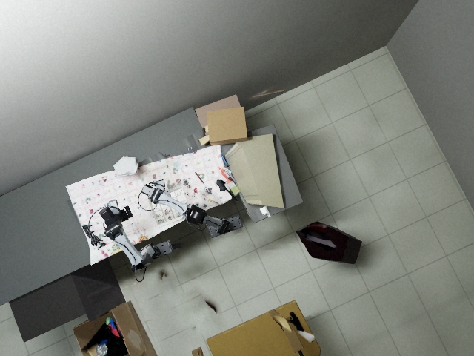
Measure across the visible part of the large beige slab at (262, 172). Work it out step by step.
Physical span: about 35.1 cm
Edges: (236, 183), (288, 162)
Apparent span = sqrt((288 - 236)^2 + (183 - 162)^2) = 56 px
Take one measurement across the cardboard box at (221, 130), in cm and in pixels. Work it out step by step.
Physical span: about 21.5 cm
Edges: (219, 109), (223, 144)
Apparent span = sqrt((223 - 219)^2 + (144 - 109)^2) = 35 px
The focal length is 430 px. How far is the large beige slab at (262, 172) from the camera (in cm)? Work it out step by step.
Distance from the camera = focal length * physical span / apparent span = 430 * 35.1 / 56 = 269.5 cm
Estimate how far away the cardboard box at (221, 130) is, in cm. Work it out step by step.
Distance from the camera = focal length * physical span / apparent span = 430 * 21.5 / 35 = 264.1 cm
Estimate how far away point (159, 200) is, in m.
2.31
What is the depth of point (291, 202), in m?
2.67
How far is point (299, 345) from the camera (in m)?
2.61
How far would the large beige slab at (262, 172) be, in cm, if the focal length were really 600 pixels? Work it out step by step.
Distance from the camera = focal length * physical span / apparent span = 600 * 35.1 / 56 = 376.1 cm
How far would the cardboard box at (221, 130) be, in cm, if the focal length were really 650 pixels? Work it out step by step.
Distance from the camera = focal length * physical span / apparent span = 650 * 21.5 / 35 = 399.3 cm
